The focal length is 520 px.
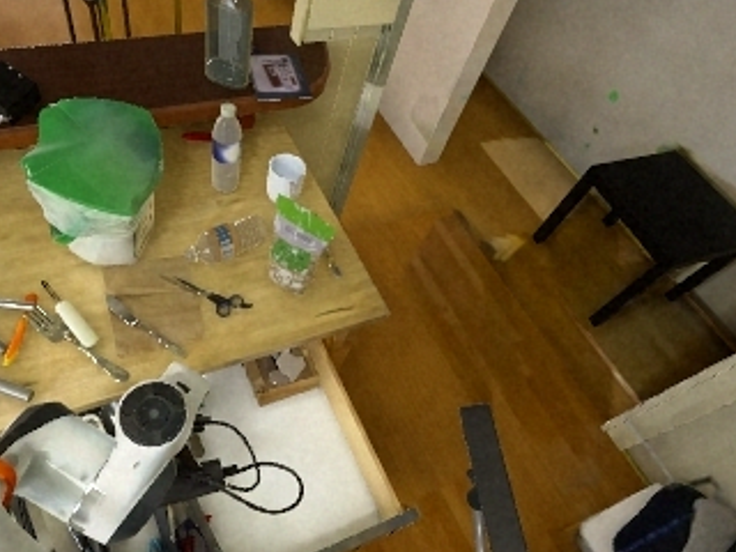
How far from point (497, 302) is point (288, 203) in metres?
1.65

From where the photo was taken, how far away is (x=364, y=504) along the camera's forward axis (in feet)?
3.46

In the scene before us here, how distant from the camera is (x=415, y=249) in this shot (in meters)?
2.46

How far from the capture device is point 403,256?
2419 mm

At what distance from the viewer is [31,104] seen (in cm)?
94.9

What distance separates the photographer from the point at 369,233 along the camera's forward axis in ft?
8.02

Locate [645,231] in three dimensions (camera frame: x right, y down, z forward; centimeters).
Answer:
(103.9, -16.4, 218.5)

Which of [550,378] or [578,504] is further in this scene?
[550,378]

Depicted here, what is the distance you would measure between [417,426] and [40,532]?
53.09 inches

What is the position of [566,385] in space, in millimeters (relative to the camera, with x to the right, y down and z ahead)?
(786, 455, 2245)

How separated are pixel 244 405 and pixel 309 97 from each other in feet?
2.33

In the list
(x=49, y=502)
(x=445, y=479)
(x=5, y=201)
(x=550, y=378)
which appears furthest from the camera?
(x=550, y=378)

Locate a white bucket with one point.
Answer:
(81, 185)

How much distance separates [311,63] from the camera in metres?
1.28

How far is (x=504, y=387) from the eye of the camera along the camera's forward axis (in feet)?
7.07

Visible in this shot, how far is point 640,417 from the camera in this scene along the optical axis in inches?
79.48

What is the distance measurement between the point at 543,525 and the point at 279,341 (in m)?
1.38
